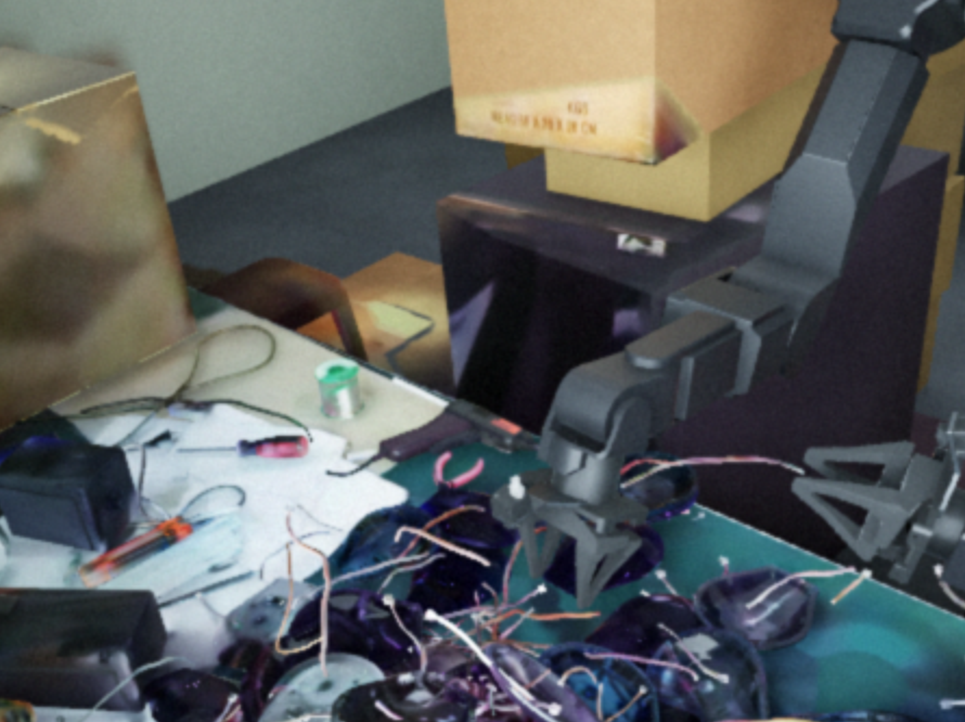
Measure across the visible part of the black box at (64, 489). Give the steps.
Physical size ≈ 11.6 cm
Edges: (57, 543), (71, 440)
Size in the image = √((71 - 57)² + (543 - 440)²) = 104 px
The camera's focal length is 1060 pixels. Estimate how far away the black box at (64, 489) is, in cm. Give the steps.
Depth = focal length · physical size / size in the image = 1060 · 11.6 / 104 = 118.2 cm
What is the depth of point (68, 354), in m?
1.462
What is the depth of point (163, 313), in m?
1.549
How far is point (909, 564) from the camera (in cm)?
81.2
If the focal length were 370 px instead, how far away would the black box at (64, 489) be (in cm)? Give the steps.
Depth = focal length · physical size / size in the image = 370 · 11.6 / 104 = 41.3 cm
